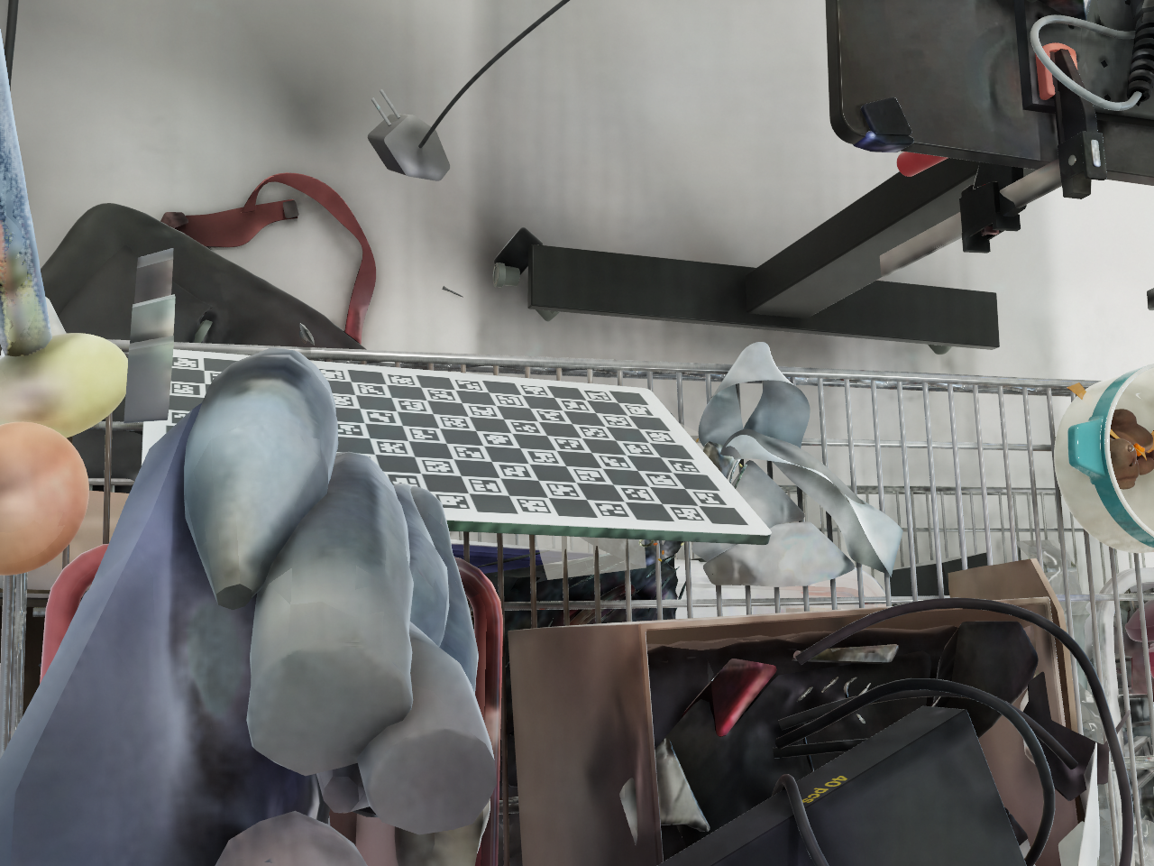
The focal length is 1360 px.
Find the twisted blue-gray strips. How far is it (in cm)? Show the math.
Pixel: (721, 440)
Edges: (722, 382), (883, 572)
Size in pixels = √((883 − 722)² + (572 − 382)²) = 249 px
Actual size ≈ 16.5 cm
Depth = focal length × actual size ÷ size in pixels = 1360 × 16.5 ÷ 249 = 90.1 cm
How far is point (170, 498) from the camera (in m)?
0.41
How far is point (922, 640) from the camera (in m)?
0.71
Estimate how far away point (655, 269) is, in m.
1.58
